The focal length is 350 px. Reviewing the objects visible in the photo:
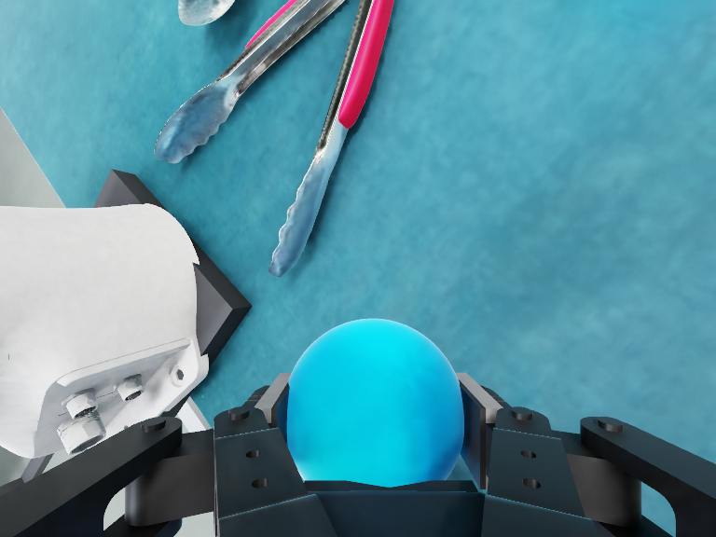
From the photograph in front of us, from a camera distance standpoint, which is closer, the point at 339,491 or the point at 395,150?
the point at 339,491

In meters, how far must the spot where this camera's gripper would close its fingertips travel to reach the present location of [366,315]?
0.096

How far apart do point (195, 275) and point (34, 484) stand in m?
0.206

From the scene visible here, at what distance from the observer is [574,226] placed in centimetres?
17.8

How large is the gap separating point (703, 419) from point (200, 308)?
28.7 cm

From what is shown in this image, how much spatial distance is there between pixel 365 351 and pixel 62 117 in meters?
0.432

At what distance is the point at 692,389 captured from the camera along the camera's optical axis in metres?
0.160

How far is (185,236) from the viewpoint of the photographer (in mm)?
262

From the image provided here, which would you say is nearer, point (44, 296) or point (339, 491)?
point (339, 491)

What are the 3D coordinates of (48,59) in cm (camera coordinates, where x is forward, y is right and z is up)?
(36.7, -32.3, 21.8)

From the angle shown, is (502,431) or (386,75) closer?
(502,431)

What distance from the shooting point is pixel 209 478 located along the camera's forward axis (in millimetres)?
81

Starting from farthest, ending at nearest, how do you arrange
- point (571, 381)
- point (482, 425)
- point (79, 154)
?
point (79, 154) → point (571, 381) → point (482, 425)

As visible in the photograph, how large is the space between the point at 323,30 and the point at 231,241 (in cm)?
16.0

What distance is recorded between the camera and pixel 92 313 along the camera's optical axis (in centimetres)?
20.1

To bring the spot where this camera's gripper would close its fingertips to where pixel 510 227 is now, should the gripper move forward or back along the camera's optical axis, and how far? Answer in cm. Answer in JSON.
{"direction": "forward", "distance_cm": 6.0}

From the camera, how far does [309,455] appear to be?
0.327 feet

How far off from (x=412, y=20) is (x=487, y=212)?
12.4 centimetres

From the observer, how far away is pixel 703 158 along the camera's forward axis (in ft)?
0.516

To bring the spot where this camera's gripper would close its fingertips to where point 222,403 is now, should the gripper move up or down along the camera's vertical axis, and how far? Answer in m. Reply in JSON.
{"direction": "down", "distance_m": 0.056}

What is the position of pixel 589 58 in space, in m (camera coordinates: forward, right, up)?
(0.174, 0.115, 0.104)

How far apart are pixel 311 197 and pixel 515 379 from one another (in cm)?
15.4

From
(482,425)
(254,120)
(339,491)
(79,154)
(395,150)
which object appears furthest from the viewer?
(79,154)

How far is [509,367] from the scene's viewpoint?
0.191 m

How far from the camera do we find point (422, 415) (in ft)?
0.318

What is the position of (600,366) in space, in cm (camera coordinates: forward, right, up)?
(17.4, 12.0, -4.9)

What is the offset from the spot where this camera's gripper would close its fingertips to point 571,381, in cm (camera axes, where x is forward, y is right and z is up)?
(4.9, 10.3, -0.8)
